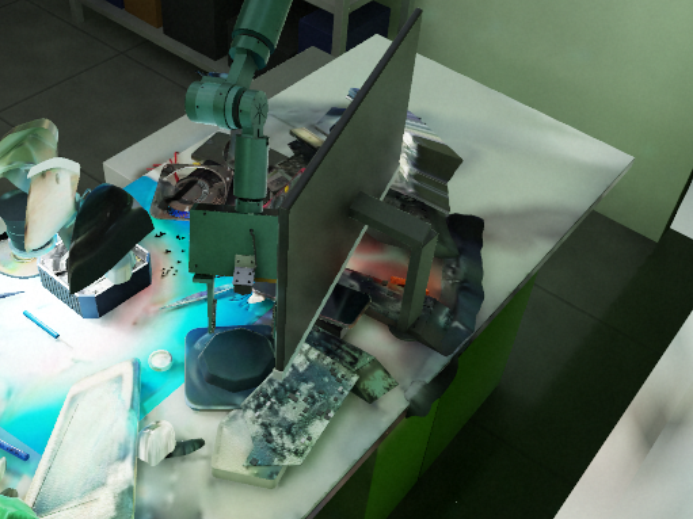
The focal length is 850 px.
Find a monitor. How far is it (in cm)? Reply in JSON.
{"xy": [324, 235], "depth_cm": 102.7}
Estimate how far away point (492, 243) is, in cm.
140.8
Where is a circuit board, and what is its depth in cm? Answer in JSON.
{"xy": [289, 438], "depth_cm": 107.4}
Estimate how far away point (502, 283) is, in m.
1.344
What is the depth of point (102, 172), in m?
2.605
